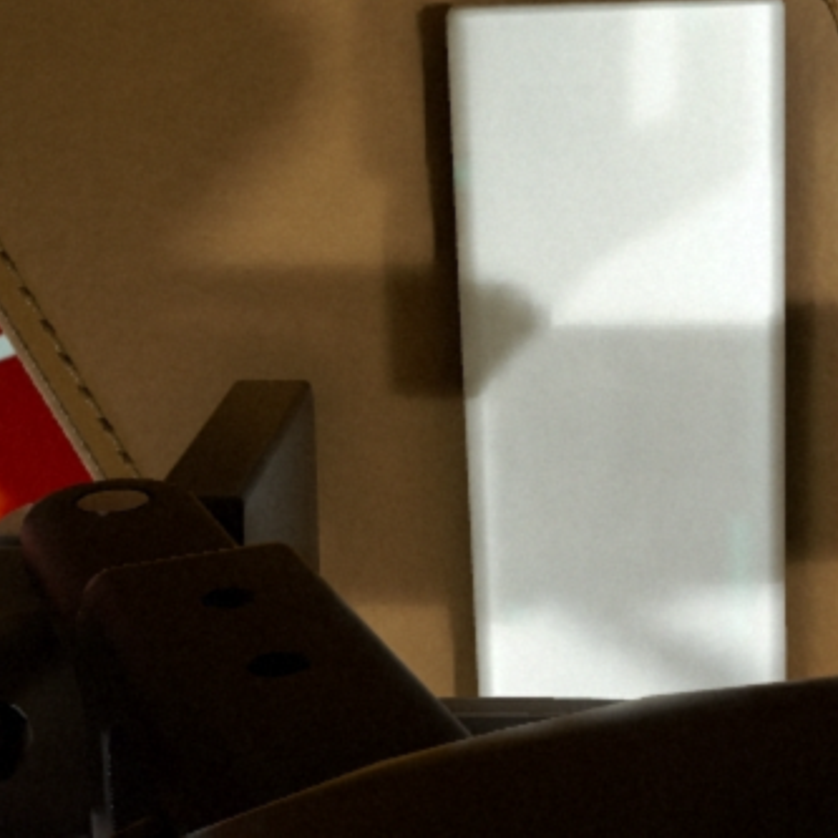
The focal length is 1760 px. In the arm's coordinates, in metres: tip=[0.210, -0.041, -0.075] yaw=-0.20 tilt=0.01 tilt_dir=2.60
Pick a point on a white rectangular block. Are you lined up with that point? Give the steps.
White rectangular block: at (632, 124)
Spot straight below the gripper: (625, 447)
Offset right in the picture: about 0.001 m
Offset up in the picture: about 0.033 m
Picture right, in the arm's axes = (cos(yaw), sin(yaw)) = (cos(-0.20), sin(-0.20)) = (0.980, -0.199)
Picture up, in the arm's axes = (-sin(yaw), cos(yaw)) = (0.199, 0.980)
Move = offset right * picture right + offset up * picture up = 0.001 * (0.980, -0.199) + 0.033 * (0.199, 0.980) = (0.008, 0.032) m
New position = tip + move = (0.210, -0.041) + (0.008, 0.032) = (0.218, -0.009) m
Distance to move = sqrt(0.008^2 + 0.032^2) = 0.033 m
Lined up (within 0.02 m)? 0.033 >= 0.02, so no
